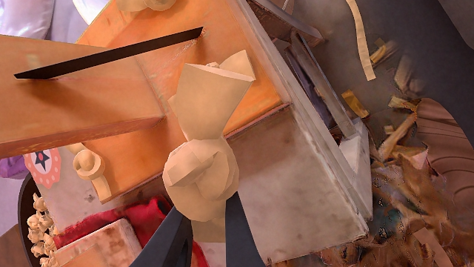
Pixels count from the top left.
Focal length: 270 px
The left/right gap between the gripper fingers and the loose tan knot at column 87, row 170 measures 122 mm left.
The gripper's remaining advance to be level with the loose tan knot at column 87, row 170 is 101 mm.
